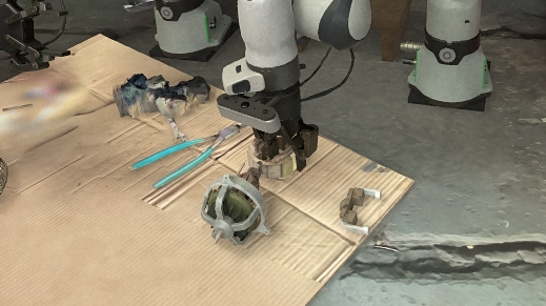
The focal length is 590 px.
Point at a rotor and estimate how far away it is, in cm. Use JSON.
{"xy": [230, 216], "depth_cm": 96.0}
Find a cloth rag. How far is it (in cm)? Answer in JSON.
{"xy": [157, 94], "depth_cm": 129.6}
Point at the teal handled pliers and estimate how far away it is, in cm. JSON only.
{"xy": [230, 128], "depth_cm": 124.4}
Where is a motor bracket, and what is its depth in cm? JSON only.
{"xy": [347, 219], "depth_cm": 98.7}
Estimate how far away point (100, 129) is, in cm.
128.4
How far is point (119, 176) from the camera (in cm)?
114.8
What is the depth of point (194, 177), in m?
1.13
